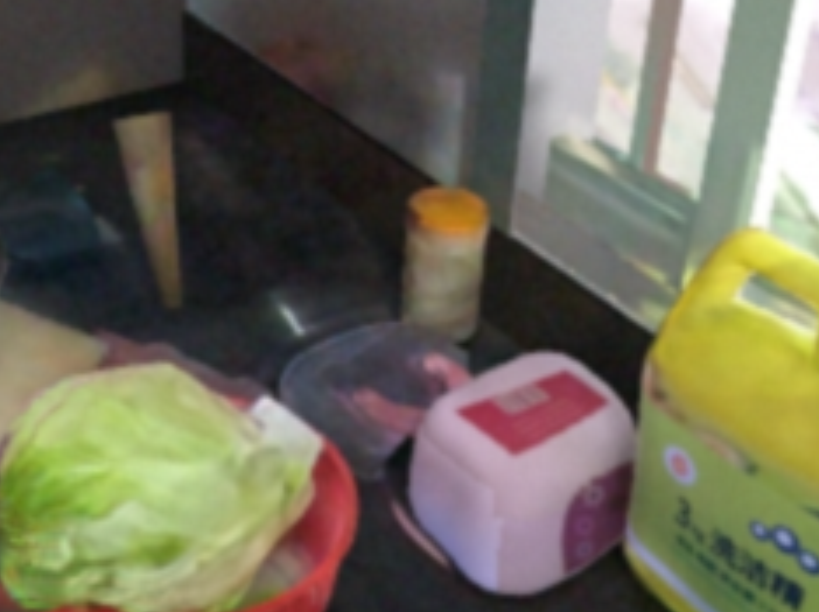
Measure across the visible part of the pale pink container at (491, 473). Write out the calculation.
Actual size ≈ 14.8 cm
Edges: (486, 374), (567, 577)
Size in pixels = sqrt((567 - 486)^2 + (577 - 374)^2) = 219 px
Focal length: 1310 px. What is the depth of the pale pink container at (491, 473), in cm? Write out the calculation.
Depth = focal length * actual size / size in pixels = 1310 * 14.8 / 219 = 88.5 cm
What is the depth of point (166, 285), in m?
1.193
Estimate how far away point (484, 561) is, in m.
0.895
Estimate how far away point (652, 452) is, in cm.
84.7
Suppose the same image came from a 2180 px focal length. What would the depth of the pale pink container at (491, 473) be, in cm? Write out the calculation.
Depth = focal length * actual size / size in pixels = 2180 * 14.8 / 219 = 147.3 cm
